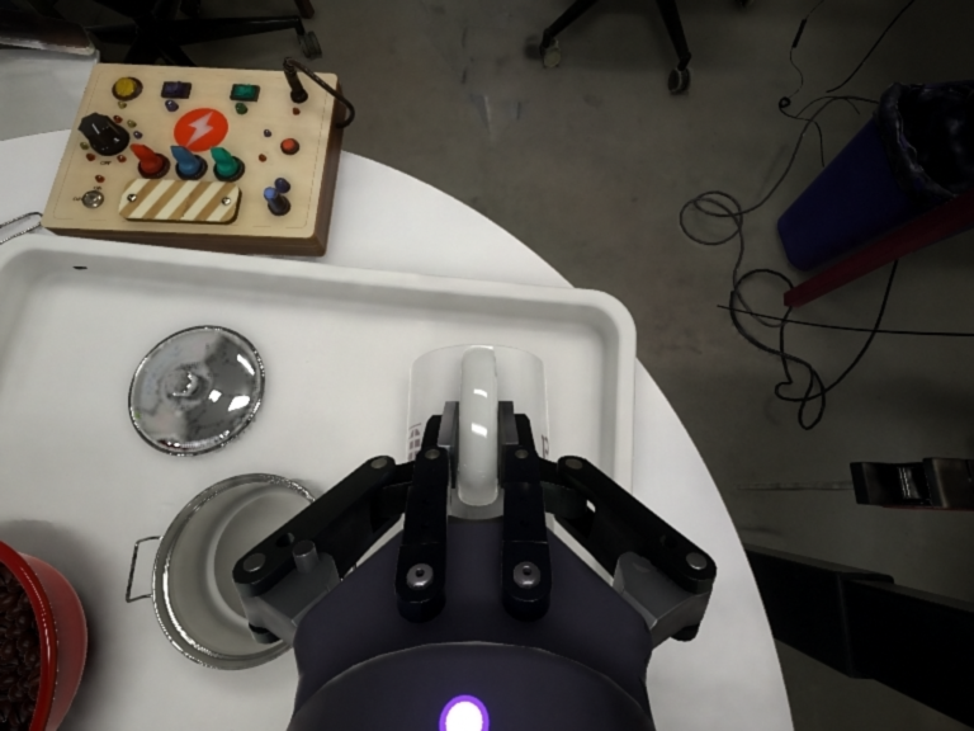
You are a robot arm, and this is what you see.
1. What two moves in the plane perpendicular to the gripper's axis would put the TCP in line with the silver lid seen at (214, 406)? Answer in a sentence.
It's 7.0 inches to the left and 1.6 inches down.
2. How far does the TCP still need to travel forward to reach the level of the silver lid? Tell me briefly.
Roughly 3.1 inches ahead of the tips.
